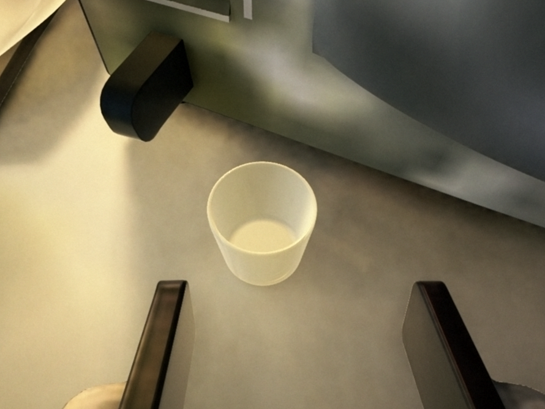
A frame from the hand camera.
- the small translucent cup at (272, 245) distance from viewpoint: 18 cm.
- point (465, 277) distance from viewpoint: 18 cm.
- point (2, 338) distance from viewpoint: 16 cm.
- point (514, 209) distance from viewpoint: 16 cm.
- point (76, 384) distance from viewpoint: 15 cm.
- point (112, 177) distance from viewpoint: 20 cm.
